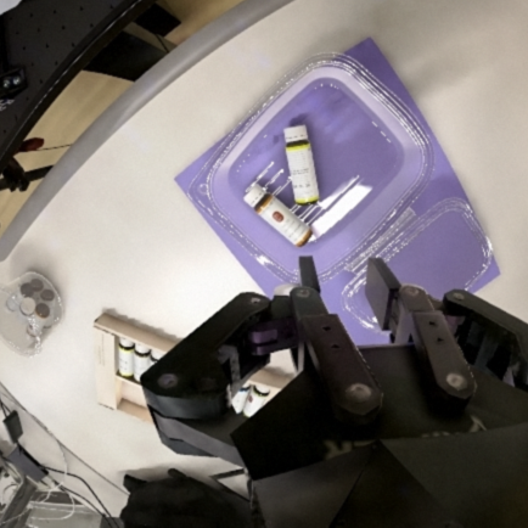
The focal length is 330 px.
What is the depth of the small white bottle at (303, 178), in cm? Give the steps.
Real size ≈ 6.4 cm
Edges: (296, 140), (308, 205)
Size in the image = √((308 - 296)² + (205 - 140)²) = 66 px
Depth = focal length × real size / size in the image = 330 × 6.4 / 66 = 32.0 cm
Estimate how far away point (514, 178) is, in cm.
33.8
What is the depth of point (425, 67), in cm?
30.1
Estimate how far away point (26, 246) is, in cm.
37.3
